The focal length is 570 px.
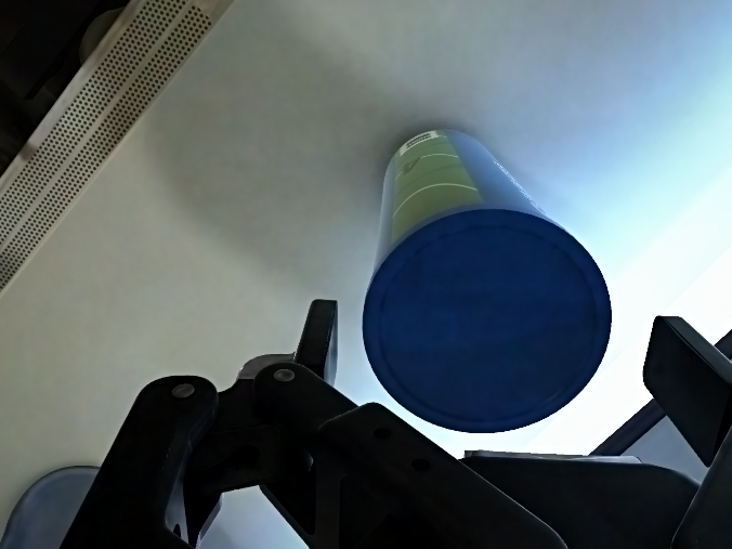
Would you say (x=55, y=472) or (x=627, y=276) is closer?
(x=627, y=276)

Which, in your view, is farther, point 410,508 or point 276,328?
point 276,328

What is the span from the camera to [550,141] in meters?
0.353

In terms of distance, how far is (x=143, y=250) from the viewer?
1.307 ft

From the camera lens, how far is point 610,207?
1.201ft

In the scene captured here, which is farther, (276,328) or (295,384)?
(276,328)

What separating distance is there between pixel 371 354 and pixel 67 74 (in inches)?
46.82

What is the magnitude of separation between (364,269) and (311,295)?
0.141 feet

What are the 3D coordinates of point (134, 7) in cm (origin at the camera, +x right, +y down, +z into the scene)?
(-20.3, -23.6, 49.6)

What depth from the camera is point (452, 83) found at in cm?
34.5

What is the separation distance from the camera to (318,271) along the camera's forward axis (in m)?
0.396

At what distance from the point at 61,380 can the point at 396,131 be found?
1.037 ft

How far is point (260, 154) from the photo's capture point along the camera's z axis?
368mm

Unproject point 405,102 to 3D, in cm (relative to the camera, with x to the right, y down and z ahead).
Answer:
(2.5, -10.8, 35.0)

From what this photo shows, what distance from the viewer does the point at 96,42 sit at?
93.5 centimetres

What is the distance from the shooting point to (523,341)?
17.4cm

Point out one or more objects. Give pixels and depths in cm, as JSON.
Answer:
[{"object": "blue lid", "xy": [506, 336], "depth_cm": 17.4}]

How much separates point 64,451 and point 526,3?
0.472 metres
